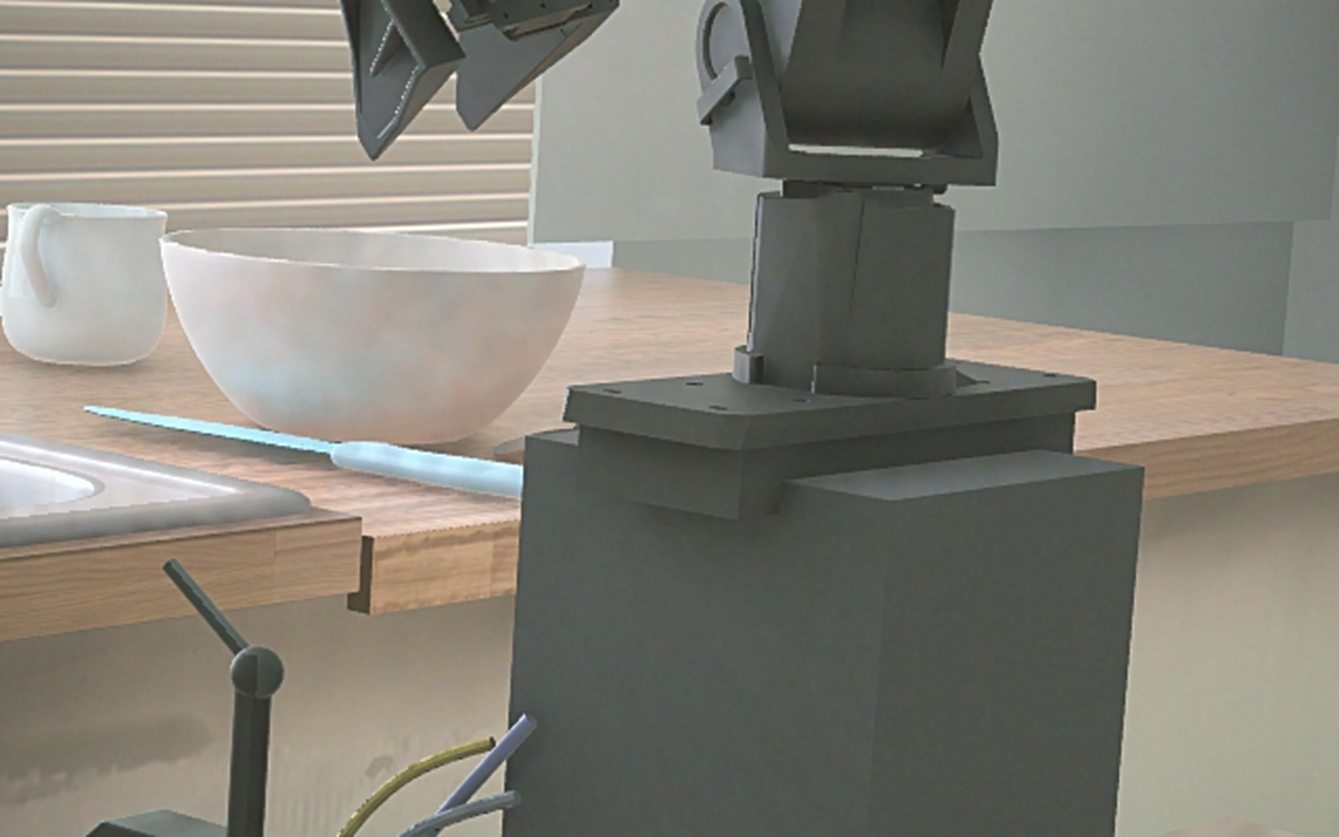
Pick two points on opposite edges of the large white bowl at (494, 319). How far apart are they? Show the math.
Physical span ≈ 16.8 cm
Opposite edges: (182, 328), (556, 345)
Span in the image = √((556 − 182)² + (345 − 328)²) = 374 px
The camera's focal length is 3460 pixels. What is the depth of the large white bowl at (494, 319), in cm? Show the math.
Depth = focal length × physical span / span in the image = 3460 × 16.8 / 374 = 155.4 cm
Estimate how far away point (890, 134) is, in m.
1.08
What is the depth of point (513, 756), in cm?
108.9
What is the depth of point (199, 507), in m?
1.27
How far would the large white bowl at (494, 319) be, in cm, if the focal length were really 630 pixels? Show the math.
Depth = focal length × physical span / span in the image = 630 × 16.8 / 374 = 28.3 cm
